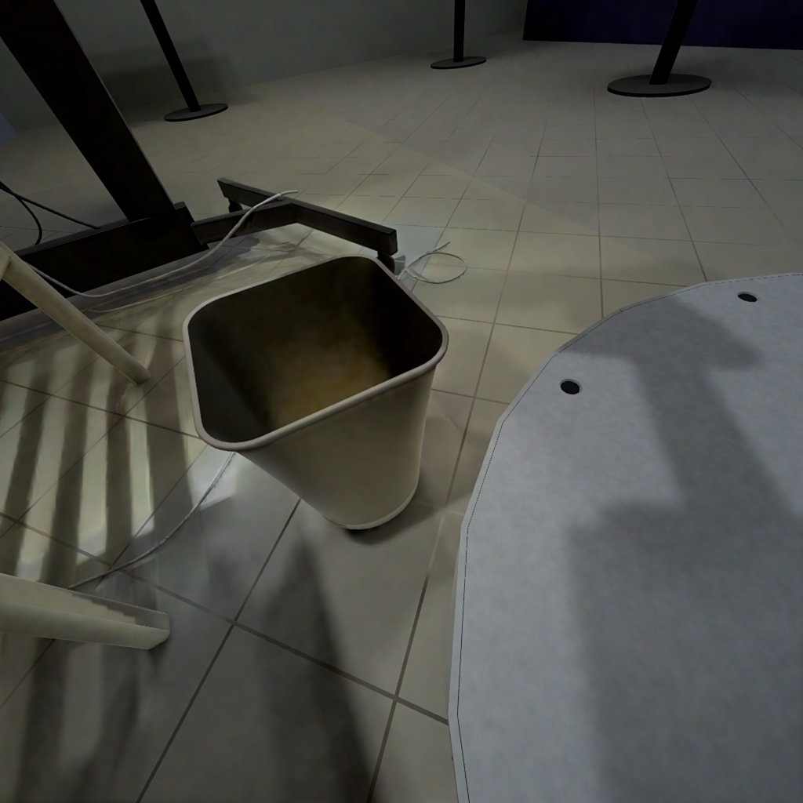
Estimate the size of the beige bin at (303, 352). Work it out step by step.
Actual size ≈ 24.4 cm
Edge pixels: (209, 299), (423, 433)
Size in the image = √((423 − 209)² + (433 − 299)²) = 252 px
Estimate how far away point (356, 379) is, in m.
0.463
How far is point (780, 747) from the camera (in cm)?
10.3
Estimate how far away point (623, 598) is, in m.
0.131
